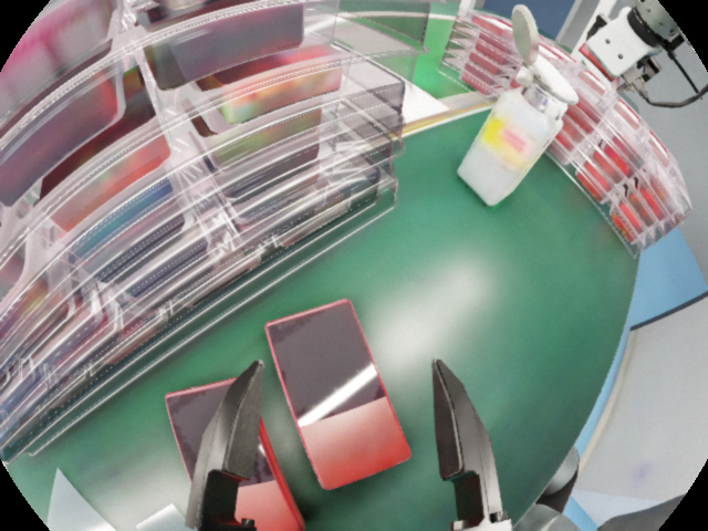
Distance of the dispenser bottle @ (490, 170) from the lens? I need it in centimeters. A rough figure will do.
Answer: Looks like 23 centimeters.
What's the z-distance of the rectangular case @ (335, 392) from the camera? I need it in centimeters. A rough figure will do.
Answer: It's 15 centimeters away.
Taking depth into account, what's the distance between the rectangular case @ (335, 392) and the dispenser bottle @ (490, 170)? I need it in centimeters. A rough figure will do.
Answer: I get 23 centimeters.
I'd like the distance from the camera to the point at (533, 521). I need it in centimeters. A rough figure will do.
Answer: The camera is 15 centimeters from the point at (533, 521).
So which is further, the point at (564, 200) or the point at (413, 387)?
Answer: The point at (564, 200) sits farther back.
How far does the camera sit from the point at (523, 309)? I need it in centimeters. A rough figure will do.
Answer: 21 centimeters.
